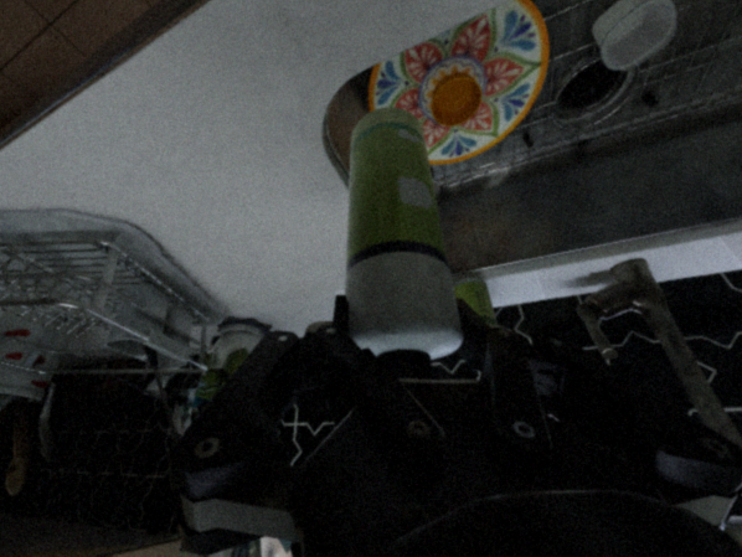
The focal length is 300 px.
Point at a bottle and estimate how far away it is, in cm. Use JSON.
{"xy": [387, 168], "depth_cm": 18.5}
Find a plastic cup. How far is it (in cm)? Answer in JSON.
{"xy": [614, 34], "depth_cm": 36.3}
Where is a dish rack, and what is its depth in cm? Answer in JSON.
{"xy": [109, 268], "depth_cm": 40.2}
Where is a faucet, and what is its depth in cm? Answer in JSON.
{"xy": [634, 280], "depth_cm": 46.5}
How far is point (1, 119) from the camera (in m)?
1.252
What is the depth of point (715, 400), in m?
0.379
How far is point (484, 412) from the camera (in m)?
0.084
